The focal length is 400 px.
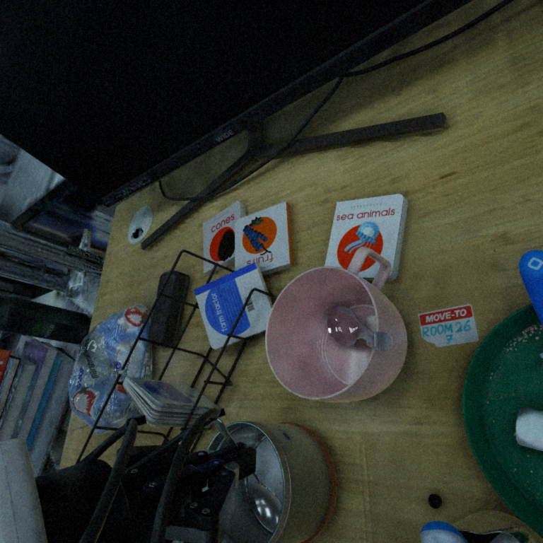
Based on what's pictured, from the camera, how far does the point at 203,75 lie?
0.526 meters

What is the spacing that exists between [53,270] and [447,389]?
1956 mm

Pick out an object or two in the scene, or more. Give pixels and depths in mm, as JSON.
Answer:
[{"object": "wire rack", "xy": [230, 384], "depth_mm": 529}, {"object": "small white book", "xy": [263, 233], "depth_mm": 567}, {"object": "round steel spoon", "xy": [271, 502], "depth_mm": 383}, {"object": "large pink container", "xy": [293, 351], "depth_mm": 432}]

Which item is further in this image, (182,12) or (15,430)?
(15,430)

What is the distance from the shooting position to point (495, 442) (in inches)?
12.68

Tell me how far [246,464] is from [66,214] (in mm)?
1289

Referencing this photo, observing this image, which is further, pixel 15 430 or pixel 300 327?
pixel 15 430

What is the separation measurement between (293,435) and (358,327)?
5.04 inches

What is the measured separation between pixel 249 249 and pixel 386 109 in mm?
260

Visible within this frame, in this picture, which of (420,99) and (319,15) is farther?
(420,99)

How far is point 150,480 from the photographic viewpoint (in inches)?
10.78

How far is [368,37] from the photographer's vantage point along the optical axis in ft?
1.450

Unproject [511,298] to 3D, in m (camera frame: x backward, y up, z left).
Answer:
(-0.351, -0.024, -0.213)

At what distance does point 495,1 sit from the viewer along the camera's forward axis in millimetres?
456

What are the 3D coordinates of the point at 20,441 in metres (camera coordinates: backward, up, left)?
(-0.189, -0.081, 0.120)

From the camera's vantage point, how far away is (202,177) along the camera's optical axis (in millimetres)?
761

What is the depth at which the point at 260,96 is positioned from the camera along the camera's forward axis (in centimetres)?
53.7

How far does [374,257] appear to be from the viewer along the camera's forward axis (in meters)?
0.378
